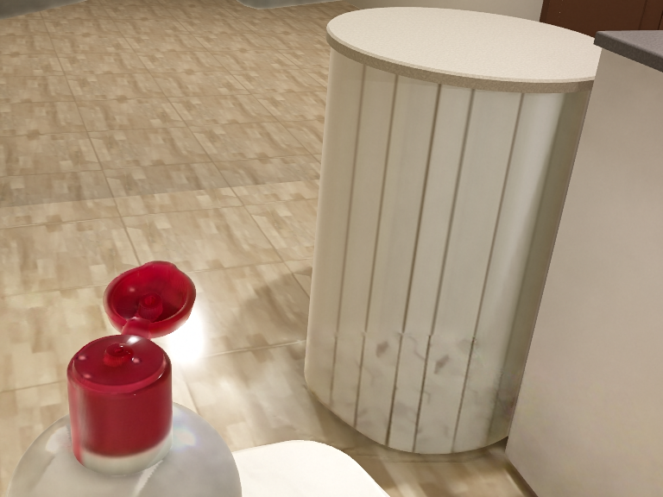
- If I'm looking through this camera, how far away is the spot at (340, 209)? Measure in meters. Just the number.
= 1.75
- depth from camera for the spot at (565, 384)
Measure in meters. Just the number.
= 1.64
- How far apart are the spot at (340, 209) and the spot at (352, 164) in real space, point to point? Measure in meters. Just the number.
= 0.12
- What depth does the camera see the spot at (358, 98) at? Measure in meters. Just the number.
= 1.61
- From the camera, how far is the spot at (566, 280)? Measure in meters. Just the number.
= 1.60
